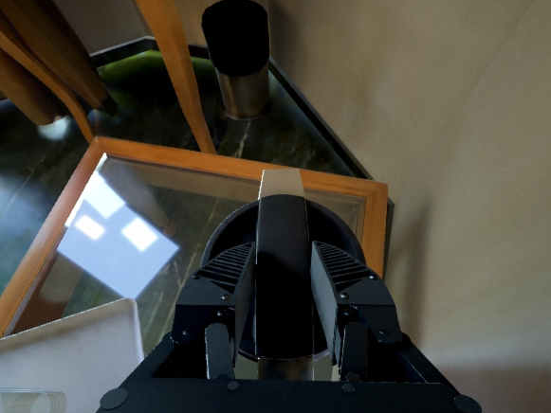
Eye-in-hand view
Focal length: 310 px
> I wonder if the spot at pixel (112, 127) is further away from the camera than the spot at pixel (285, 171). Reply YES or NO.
YES
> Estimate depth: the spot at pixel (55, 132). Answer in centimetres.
About 116.1 cm.
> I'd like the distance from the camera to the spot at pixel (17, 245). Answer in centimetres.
96.2 cm from the camera.
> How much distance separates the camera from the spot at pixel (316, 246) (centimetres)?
Close to 16.5 cm.
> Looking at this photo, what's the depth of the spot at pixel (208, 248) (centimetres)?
It's roughly 19.0 cm from the lens.
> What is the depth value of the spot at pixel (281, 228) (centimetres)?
Depth: 18.4 cm.
